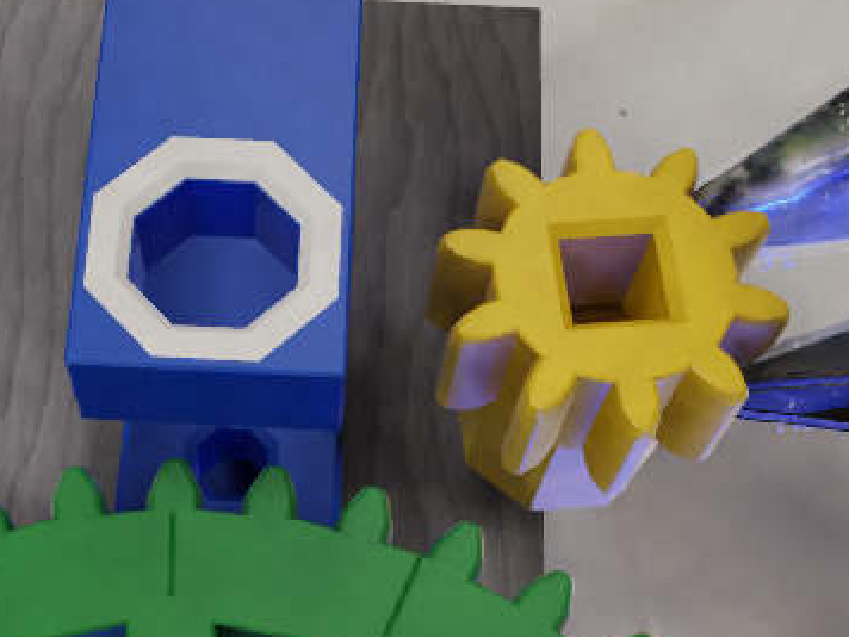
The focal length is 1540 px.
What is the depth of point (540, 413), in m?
0.14
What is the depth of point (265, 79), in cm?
14.1
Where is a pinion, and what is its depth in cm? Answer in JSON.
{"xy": [604, 268], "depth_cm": 15.7}
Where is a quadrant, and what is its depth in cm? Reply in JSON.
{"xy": [101, 602], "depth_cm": 14.1}
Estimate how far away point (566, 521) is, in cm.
39.2
